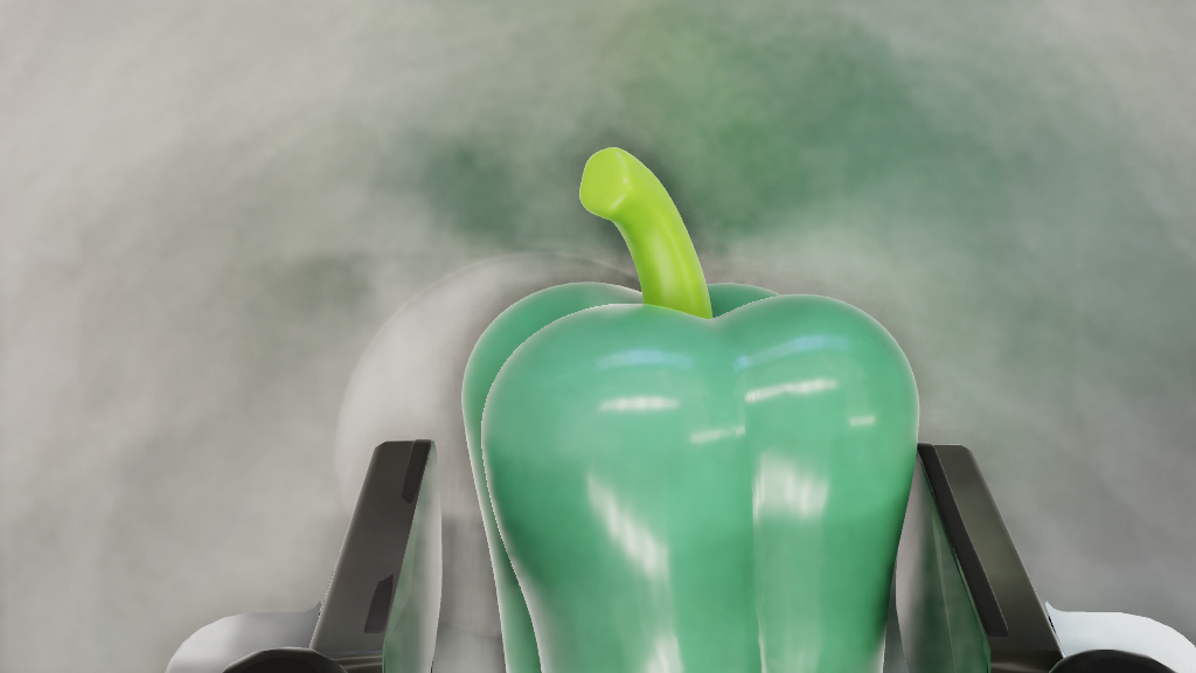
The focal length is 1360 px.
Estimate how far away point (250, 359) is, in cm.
15.6
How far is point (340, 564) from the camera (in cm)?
12.4
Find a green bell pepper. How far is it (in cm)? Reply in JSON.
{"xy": [683, 409], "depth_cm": 12.6}
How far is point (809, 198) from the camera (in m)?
0.16
